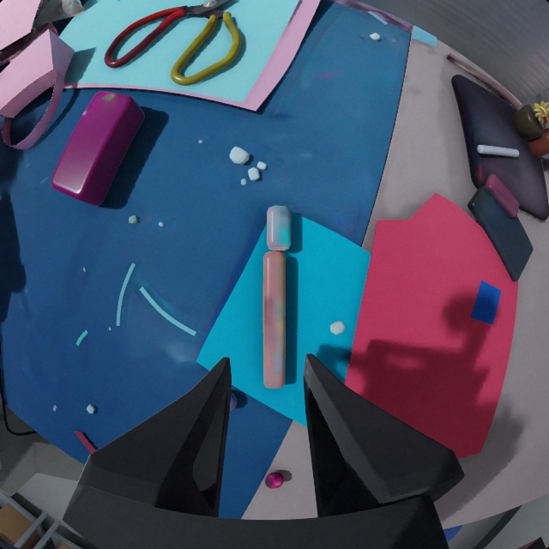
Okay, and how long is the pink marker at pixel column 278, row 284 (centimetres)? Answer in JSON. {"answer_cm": 9.0}
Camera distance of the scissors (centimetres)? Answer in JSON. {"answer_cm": 16.4}
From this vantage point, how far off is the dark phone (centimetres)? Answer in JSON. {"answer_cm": 17.7}
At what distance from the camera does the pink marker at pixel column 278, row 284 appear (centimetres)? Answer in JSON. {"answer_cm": 16.5}
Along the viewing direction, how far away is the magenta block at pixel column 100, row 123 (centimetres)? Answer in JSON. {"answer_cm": 14.4}
